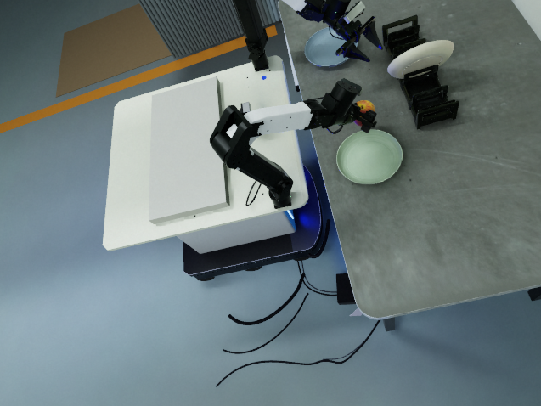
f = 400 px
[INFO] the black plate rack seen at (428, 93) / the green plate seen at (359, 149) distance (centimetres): 26
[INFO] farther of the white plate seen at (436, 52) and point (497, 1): point (497, 1)
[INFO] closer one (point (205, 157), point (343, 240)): point (343, 240)
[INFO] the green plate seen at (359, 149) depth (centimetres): 126
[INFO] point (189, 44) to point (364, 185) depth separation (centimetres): 155
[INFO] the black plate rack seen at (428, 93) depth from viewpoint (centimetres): 121
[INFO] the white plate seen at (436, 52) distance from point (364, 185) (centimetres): 43
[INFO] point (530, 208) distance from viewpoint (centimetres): 105
